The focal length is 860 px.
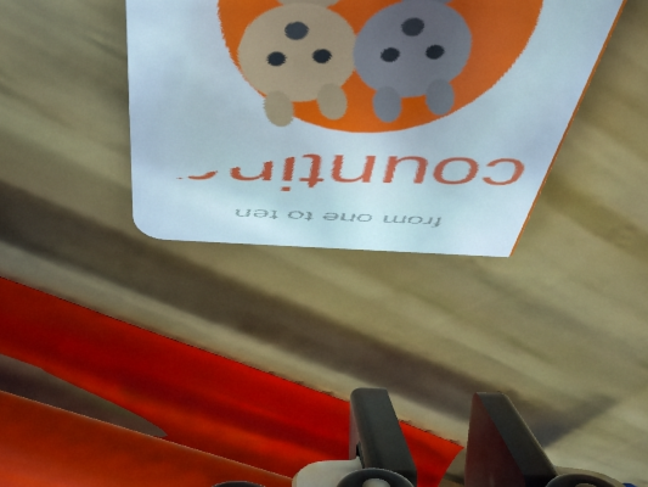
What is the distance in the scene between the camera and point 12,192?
0.667 feet

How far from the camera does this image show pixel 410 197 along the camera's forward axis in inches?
7.52

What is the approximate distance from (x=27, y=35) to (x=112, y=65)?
0.057 feet

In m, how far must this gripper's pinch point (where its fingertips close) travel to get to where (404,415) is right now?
0.12

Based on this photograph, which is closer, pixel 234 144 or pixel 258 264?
pixel 234 144

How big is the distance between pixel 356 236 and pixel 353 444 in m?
0.06

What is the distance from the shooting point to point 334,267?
0.752 feet

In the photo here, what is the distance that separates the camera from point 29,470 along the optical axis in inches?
6.53

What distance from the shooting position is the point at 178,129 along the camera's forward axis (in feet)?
0.57

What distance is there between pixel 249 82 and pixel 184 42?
0.59 inches

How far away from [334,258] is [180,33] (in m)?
0.09

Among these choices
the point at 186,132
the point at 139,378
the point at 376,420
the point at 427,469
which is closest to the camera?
the point at 376,420

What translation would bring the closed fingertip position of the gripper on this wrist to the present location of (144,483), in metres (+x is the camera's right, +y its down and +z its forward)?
(-0.057, 0.011, 0.005)

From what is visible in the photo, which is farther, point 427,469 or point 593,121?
point 427,469

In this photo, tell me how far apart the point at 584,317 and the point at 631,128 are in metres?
0.07

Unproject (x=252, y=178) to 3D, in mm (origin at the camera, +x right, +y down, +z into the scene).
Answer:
(-15, -14, 184)

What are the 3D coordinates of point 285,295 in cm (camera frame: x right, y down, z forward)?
(-1.1, 1.4, 23.7)

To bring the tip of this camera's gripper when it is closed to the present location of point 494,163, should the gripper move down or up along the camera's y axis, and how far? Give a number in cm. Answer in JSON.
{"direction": "up", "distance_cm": 5.5}

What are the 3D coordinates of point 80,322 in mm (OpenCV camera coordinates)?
(-67, 22, 237)

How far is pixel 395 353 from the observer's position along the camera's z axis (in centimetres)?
26.0

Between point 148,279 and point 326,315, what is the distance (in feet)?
0.17

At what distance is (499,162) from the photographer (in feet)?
0.61

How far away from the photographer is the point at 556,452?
12.17 inches

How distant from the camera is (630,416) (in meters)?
0.29

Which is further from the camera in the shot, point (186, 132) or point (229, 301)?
point (229, 301)

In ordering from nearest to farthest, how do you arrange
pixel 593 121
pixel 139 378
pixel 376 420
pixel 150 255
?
pixel 376 420, pixel 593 121, pixel 150 255, pixel 139 378

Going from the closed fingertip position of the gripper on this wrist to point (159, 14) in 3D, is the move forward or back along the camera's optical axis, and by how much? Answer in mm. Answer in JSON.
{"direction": "back", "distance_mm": 19}
